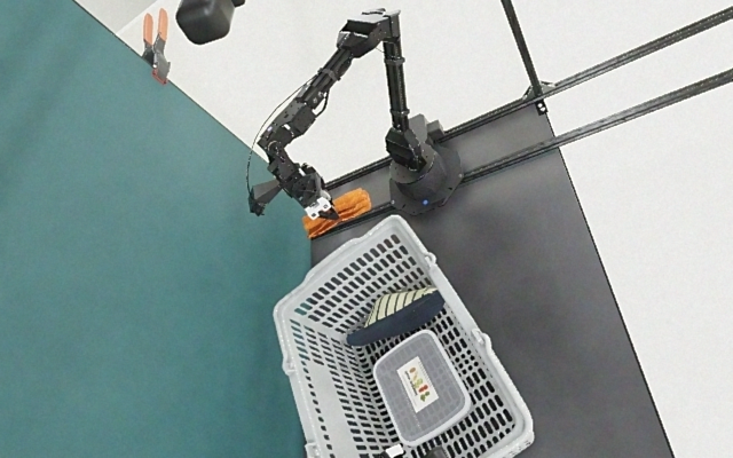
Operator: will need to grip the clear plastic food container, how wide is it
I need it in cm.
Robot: 15.7 centimetres
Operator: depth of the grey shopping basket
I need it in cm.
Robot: 79.3 centimetres
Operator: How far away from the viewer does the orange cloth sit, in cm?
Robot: 97.9 centimetres
